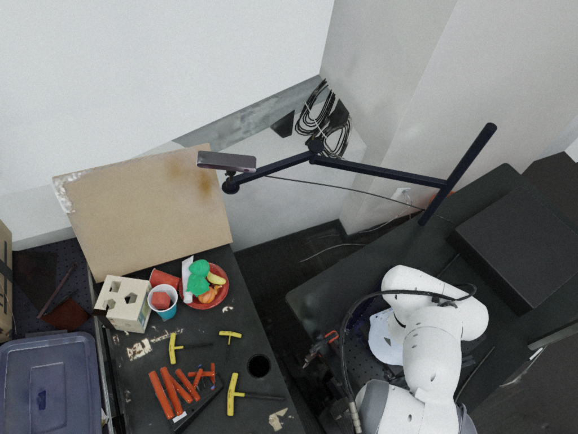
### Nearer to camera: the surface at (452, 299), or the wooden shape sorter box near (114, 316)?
The surface at (452, 299)

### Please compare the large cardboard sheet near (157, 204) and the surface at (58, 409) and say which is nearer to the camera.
The surface at (58, 409)

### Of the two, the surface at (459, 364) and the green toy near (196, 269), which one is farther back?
The green toy near (196, 269)

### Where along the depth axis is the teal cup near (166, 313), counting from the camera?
4.6 feet

